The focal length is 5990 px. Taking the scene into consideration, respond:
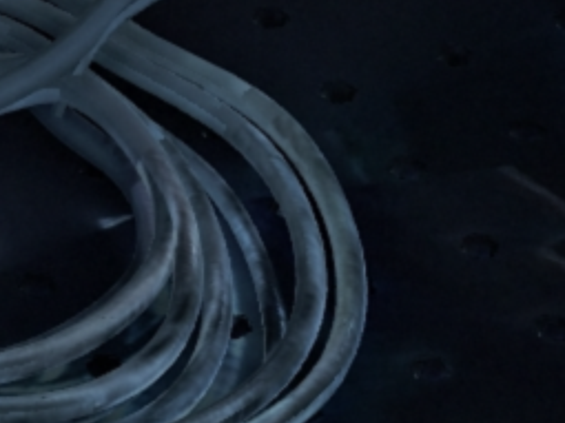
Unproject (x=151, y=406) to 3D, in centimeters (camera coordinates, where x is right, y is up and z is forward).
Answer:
(-2.2, -3.3, 101.6)

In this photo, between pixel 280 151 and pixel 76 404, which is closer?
pixel 76 404

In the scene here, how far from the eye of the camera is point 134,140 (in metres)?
1.07

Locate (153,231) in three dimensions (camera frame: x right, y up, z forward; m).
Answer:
(-0.023, -0.003, 1.052)

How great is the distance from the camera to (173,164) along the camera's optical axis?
1071mm

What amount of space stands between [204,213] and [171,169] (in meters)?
0.01

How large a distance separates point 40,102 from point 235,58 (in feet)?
0.16

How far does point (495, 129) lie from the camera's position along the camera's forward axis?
1.10 m

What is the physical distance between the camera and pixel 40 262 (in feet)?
3.50

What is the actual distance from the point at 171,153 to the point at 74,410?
0.257 ft

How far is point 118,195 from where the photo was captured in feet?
3.56

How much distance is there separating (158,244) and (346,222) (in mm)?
39

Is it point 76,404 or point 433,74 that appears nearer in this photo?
point 76,404

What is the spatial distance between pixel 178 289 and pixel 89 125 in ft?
0.19

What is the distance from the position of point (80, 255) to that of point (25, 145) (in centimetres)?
3.3

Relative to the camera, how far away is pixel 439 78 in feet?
3.66

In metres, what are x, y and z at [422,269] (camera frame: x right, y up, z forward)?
(0.025, -0.010, 1.072)

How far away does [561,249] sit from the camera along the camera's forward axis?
1.08 metres

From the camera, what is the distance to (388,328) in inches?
41.68

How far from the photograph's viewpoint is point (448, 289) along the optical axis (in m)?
1.07
